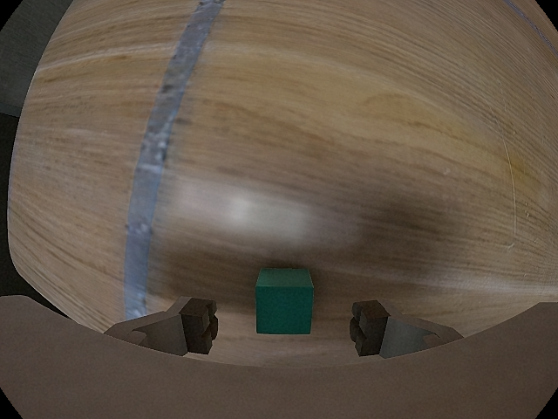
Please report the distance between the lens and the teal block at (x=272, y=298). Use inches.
3.6 in

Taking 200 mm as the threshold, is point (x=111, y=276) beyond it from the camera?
no

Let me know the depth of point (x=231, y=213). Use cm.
11.5 cm

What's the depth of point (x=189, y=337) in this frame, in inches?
2.8 in

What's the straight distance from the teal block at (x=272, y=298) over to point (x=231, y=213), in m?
0.048 m

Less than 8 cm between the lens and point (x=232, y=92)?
no

